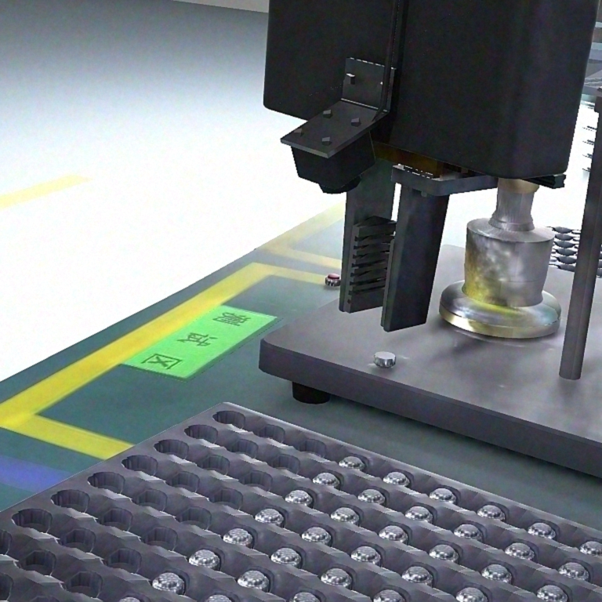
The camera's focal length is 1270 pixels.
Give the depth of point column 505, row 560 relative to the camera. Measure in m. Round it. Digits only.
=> 0.42
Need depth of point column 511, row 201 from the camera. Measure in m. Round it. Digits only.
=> 0.60
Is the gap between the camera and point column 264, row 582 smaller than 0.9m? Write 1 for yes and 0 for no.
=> 1
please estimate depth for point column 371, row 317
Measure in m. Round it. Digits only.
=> 0.62
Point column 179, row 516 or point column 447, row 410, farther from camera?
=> point column 447, row 410
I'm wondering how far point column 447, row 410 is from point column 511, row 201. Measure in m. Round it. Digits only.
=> 0.12
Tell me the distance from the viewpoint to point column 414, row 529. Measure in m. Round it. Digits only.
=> 0.43
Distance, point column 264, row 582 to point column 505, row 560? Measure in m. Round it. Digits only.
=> 0.08
